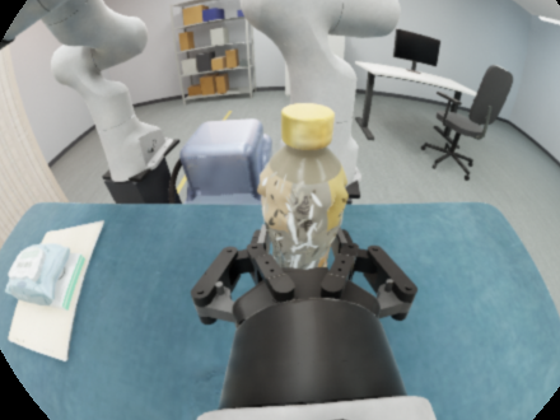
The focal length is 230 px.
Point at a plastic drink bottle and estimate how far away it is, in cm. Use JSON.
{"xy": [307, 234], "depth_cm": 14.8}
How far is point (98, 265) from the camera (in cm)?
28.6
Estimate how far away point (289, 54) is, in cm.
28.1
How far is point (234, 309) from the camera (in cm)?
10.9
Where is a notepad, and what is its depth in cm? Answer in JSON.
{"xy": [71, 238], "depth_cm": 31.4}
